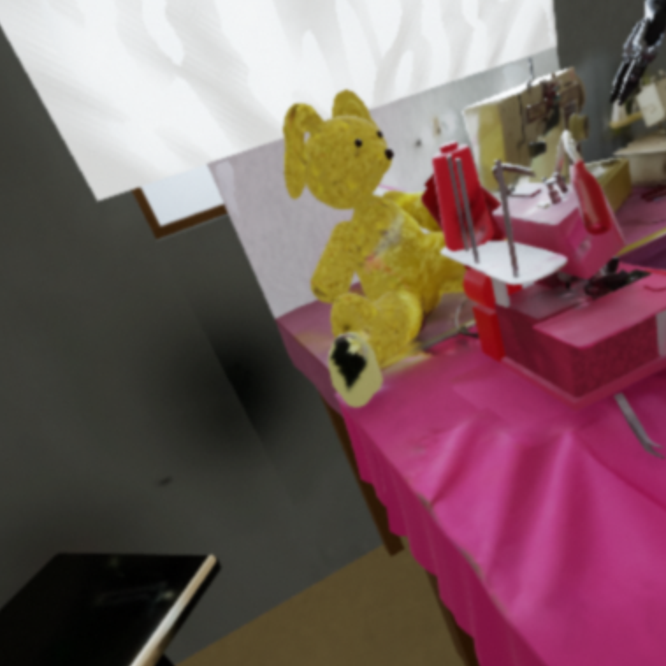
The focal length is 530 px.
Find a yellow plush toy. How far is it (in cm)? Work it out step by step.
Position in the image: (348, 174)
Opposite edges: (289, 107), (418, 333)
Span in pixels = sqrt((418 - 289)^2 + (333 - 107)^2) = 260 px
Physical span: about 36.9 cm
Depth = focal length * physical span / span in pixels = 530 * 36.9 / 260 = 75.2 cm
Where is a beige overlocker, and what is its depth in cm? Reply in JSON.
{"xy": [652, 153], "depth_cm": 116.4}
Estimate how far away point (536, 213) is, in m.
0.547
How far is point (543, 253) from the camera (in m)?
0.541
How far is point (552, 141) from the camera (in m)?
1.039
